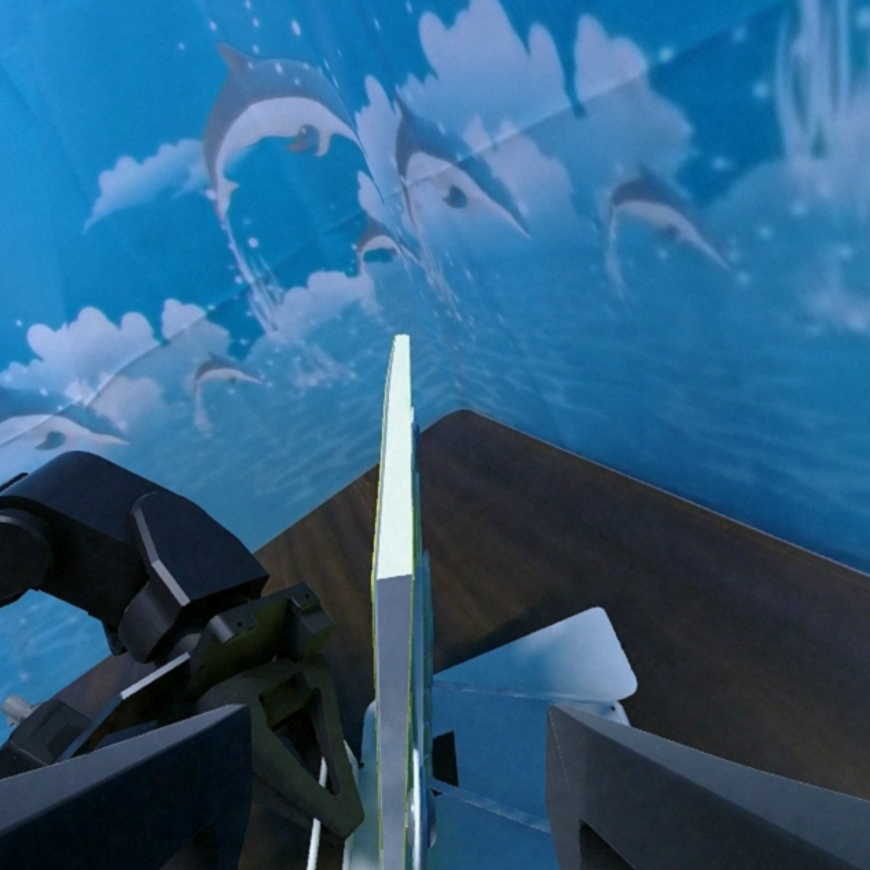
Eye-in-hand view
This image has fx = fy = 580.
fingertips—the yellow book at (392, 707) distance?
About 0.031 meters
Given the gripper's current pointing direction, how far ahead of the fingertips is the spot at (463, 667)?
About 0.268 meters
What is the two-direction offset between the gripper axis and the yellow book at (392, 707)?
0.001 meters to the left, 0.010 meters down
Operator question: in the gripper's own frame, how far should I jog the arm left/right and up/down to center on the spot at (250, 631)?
0.070 meters to the left, 0.062 meters down
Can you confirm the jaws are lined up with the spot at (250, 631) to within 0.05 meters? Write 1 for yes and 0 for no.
0
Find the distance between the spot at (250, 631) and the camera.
About 0.266 meters
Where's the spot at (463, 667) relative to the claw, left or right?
Right
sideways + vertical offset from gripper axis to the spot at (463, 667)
0.038 meters to the right, 0.120 meters down
